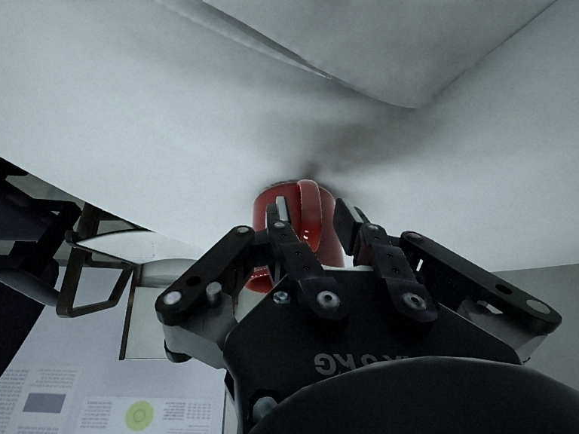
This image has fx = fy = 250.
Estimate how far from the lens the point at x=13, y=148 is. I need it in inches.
Somewhere near 6.4 in.
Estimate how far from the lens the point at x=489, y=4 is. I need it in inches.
Somewhere near 3.6 in.
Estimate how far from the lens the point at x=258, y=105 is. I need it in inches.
Somewhere near 5.8 in.
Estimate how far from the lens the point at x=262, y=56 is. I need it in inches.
Somewhere near 4.8 in.
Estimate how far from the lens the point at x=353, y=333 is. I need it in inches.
Somewhere near 2.9 in.
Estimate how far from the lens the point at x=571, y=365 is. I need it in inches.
Somewhere near 23.1 in.
